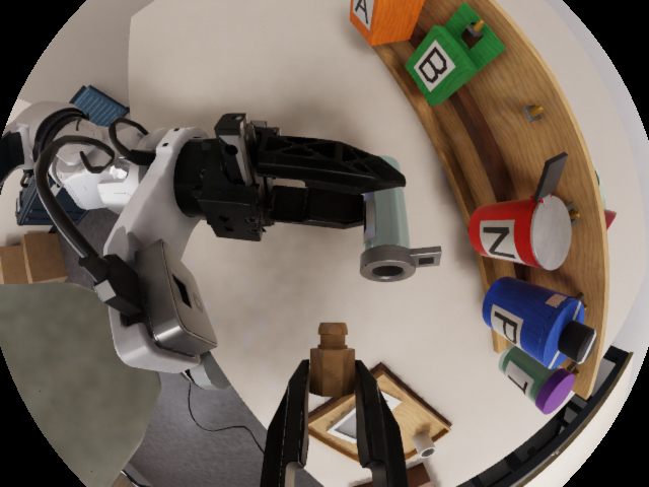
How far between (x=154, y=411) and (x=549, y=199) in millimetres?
1939

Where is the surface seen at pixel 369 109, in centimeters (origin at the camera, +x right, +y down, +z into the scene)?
(4.7, -14.1, 21.5)

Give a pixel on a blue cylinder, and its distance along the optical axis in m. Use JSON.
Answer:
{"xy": [555, 342], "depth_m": 0.082}

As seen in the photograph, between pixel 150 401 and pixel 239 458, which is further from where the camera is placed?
pixel 239 458

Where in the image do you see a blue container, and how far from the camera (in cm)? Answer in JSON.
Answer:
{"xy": [518, 305], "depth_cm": 11.8}

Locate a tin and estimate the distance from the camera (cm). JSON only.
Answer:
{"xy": [496, 226], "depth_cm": 12.1}

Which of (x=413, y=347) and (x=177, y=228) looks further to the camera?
(x=413, y=347)

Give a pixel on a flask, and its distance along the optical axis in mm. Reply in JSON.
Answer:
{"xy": [381, 234], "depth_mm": 105}

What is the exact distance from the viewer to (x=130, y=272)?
2.38 inches

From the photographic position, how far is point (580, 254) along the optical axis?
0.092m

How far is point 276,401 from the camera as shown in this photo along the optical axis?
0.228 meters

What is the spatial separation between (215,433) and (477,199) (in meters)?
1.670

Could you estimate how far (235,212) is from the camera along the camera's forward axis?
0.102 m

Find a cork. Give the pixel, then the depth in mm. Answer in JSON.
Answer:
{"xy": [330, 360], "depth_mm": 94}

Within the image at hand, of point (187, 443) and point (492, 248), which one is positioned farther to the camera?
point (187, 443)

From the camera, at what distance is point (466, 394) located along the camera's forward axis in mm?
230

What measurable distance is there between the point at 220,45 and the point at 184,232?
27.6 centimetres

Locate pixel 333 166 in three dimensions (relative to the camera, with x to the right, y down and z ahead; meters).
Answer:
(0.004, -0.035, 0.104)

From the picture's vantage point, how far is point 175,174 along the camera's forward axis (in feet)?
0.331

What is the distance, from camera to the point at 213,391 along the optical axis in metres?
0.980

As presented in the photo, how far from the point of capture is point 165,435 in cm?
100.2

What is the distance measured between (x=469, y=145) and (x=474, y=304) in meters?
0.173
